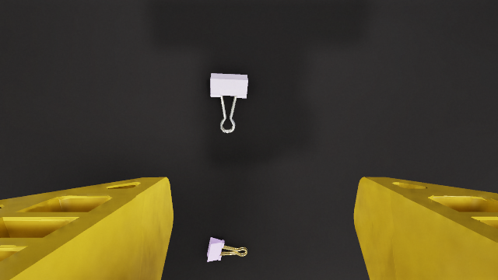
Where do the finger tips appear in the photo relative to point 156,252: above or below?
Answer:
In the photo, the finger tips are above point 156,252.
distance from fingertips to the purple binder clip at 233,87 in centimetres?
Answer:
The straight-line distance between the gripper tips and the purple binder clip at 233,87 is 10.2 cm.
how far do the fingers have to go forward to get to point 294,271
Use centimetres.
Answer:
The approach-axis offset between the TCP and point 294,271 is 10.7 cm.
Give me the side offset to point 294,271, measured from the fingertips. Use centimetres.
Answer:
Lining my fingers up with point 294,271 takes a sideways move of 2.9 cm to the right.
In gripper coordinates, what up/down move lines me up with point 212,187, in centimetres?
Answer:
The TCP, moving up or down in the gripper's own frame to center on point 212,187, needs to go 6.9 cm down.
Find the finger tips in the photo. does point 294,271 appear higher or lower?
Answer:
In the photo, point 294,271 appears lower than the finger tips.
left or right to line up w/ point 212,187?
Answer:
Measured against the claw, point 212,187 lies left.
